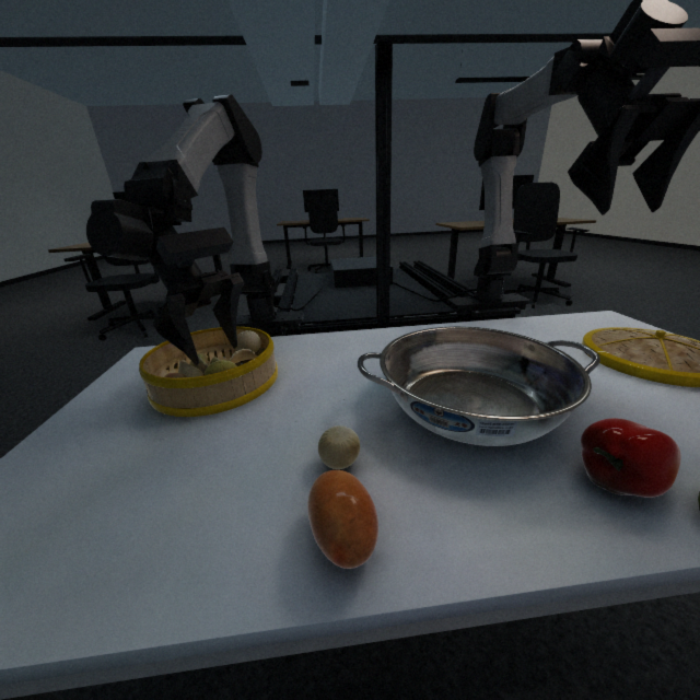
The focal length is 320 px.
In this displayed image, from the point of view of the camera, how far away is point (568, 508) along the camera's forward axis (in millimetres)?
329

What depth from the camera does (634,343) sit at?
0.588 metres

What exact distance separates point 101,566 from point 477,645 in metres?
0.945

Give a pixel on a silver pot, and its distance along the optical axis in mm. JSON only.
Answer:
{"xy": [512, 398], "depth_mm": 504}

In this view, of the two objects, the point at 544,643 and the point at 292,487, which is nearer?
the point at 292,487

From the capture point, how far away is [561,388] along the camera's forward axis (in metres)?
0.468

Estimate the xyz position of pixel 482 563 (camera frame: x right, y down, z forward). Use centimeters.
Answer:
(11.6, 18.7, 28.3)

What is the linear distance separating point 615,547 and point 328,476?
26.6 centimetres

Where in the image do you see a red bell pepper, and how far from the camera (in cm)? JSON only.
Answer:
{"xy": [613, 448], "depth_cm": 32.7}

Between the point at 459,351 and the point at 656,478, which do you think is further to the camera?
the point at 459,351

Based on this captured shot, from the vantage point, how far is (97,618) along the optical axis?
25.7cm

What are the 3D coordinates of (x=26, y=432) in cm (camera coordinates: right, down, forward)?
(-170.3, 43.5, 170.4)

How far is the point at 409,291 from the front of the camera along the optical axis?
1.167 m

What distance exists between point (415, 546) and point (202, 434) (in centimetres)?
31.8

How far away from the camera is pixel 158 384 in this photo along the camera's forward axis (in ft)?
1.579

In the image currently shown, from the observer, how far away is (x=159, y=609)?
261mm

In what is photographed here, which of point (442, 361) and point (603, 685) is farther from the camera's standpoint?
point (603, 685)

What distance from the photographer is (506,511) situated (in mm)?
329

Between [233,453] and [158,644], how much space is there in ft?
0.657
